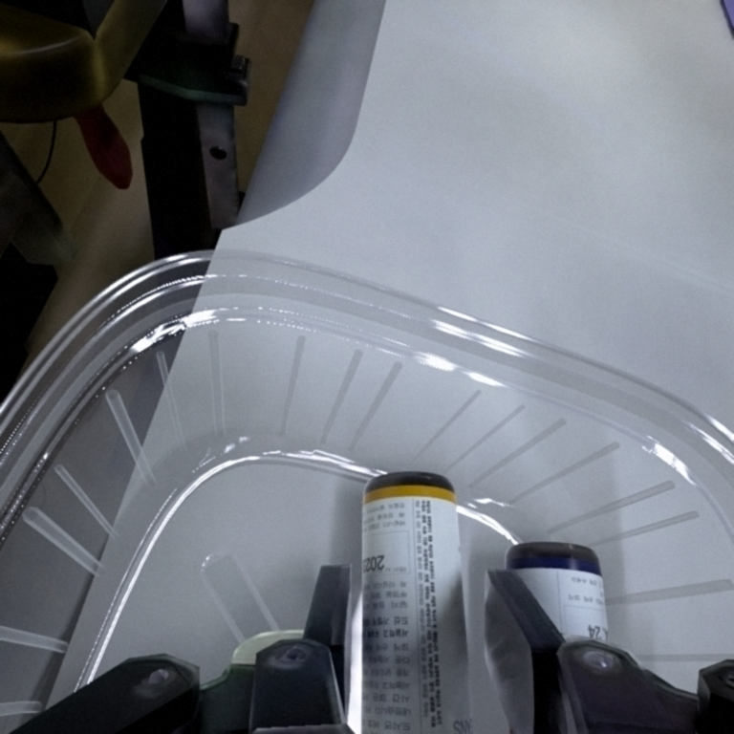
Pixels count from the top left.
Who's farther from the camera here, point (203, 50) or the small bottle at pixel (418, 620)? point (203, 50)
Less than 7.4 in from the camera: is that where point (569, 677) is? yes
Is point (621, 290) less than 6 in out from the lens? no
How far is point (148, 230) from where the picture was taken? roughly 40.1 in
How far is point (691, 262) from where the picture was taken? roughly 9.5 in
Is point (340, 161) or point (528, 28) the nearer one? point (340, 161)
